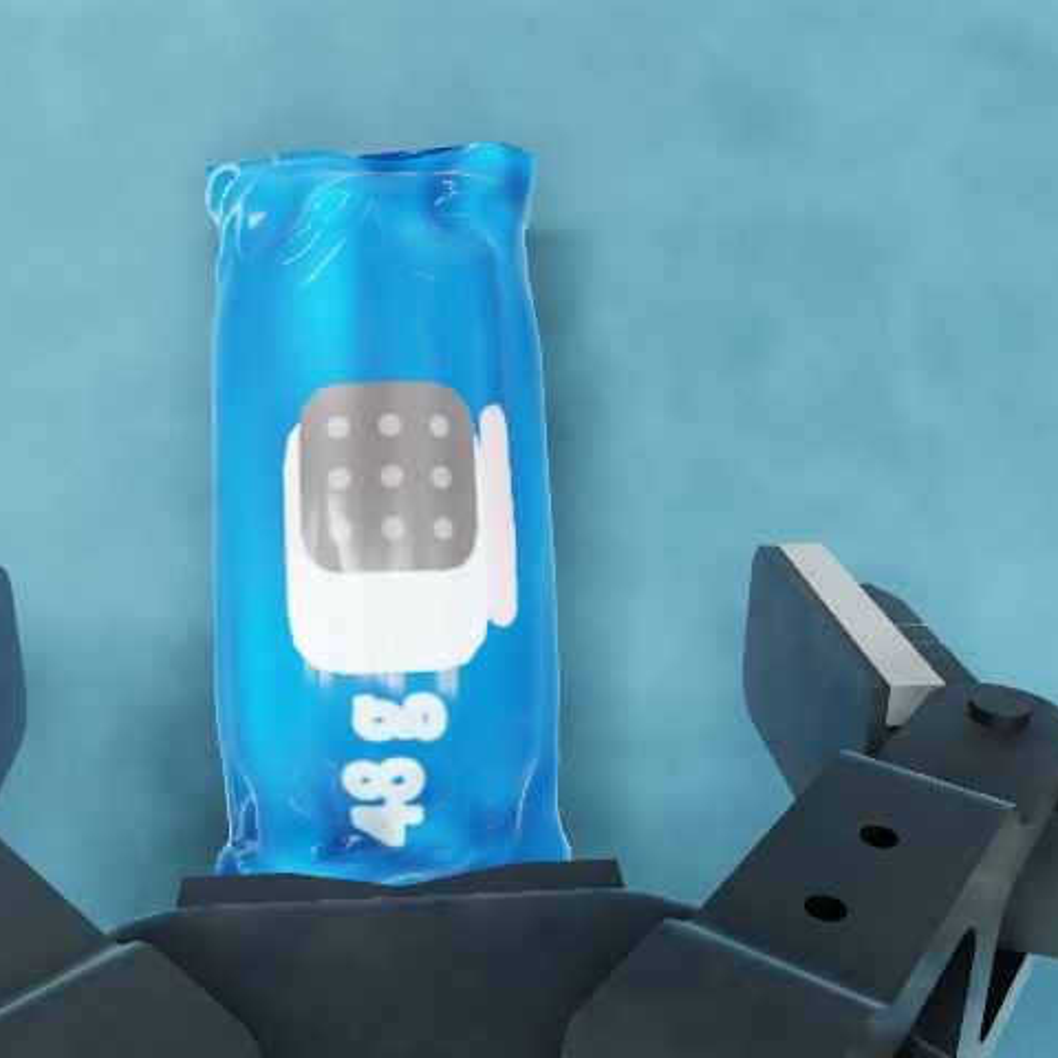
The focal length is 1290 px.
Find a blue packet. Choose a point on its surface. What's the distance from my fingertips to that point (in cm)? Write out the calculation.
Where the fingertips would meet: pixel (388, 609), depth ~ 15.6 cm
Blue packet: pixel (325, 373), depth ~ 14.9 cm
Forward = object depth - fingertip depth = 14.9 - 15.6 = -0.7 cm
Right of the fingertips ~ -0.7 cm
Down from the fingertips ~ -2.8 cm
Total distance = sqrt(forward**2 + right**2 + down**2) = sqrt((-0.7)**2 + (-0.7)**2 + (-2.8)**2) = 3.0 cm
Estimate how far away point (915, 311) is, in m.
0.198
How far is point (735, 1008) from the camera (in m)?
0.066
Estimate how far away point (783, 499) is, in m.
0.193
